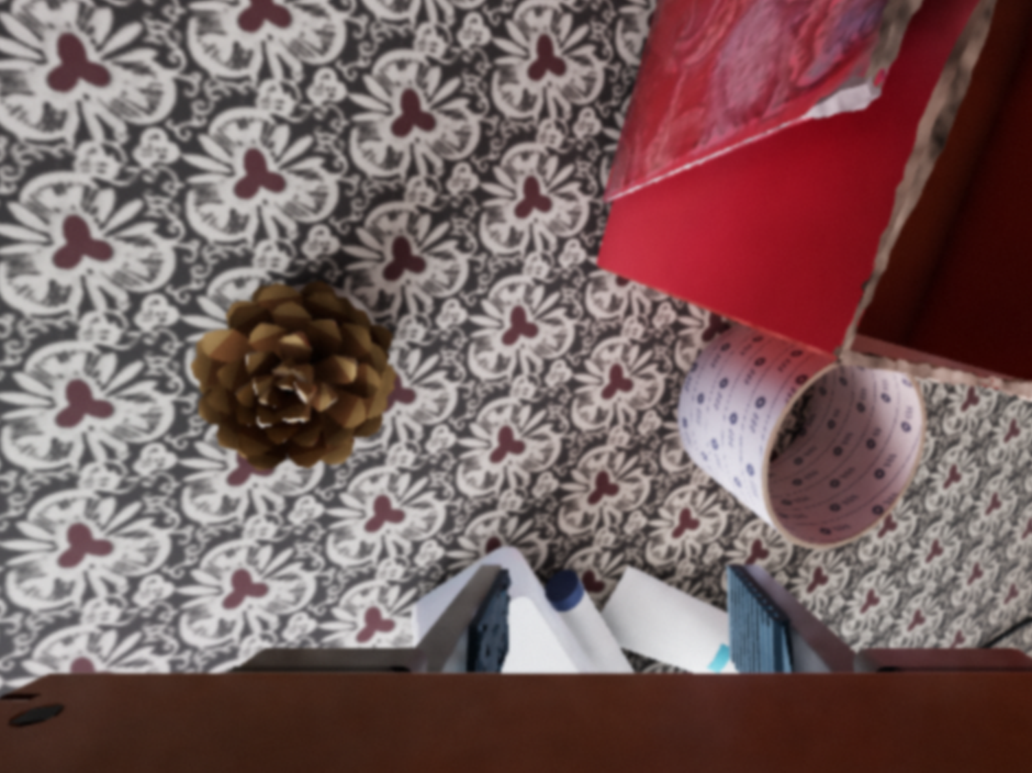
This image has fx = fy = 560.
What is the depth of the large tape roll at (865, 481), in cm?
21.9
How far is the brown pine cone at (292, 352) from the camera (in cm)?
14.4
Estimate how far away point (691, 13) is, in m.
0.18
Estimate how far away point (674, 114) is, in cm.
17.3
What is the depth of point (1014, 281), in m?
0.25
